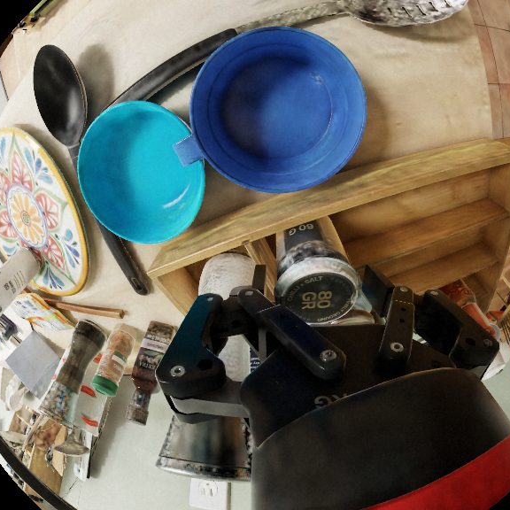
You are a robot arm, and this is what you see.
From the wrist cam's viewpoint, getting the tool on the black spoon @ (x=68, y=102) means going up.
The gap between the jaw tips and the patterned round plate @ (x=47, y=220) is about thirteen inches.
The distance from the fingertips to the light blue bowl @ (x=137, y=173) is seven inches.
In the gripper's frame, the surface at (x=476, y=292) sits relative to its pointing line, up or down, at two inches down.
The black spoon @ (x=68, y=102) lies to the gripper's left.
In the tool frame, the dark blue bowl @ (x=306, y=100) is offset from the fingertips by zero inches to the left, five inches up and one inch forward.
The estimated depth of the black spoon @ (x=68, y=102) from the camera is five inches.
